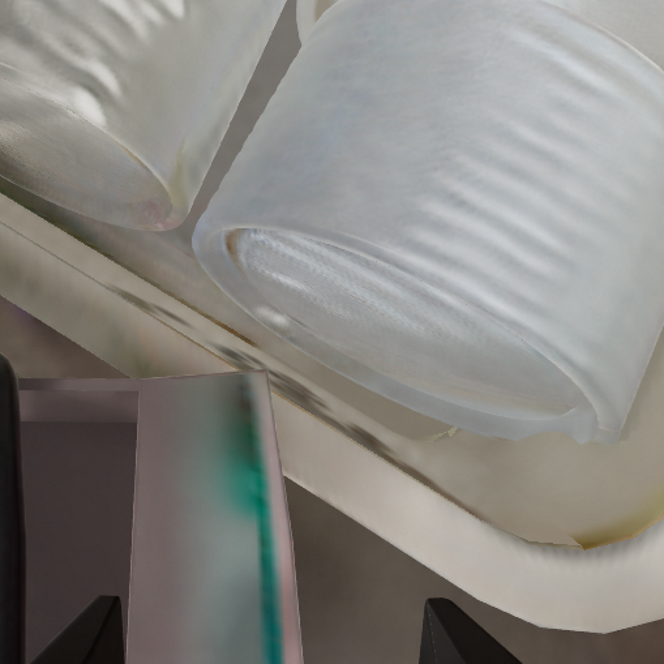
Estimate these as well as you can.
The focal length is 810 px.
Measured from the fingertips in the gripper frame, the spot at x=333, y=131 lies 16 mm to the right, 48 mm up and 105 mm forward.
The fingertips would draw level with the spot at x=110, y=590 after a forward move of 54 mm.
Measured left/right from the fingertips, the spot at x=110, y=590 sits 32 mm to the left.
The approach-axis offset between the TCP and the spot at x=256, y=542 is 25 mm.
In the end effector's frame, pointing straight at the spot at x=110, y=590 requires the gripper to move down.
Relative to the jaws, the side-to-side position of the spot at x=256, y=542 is 2 mm to the left.
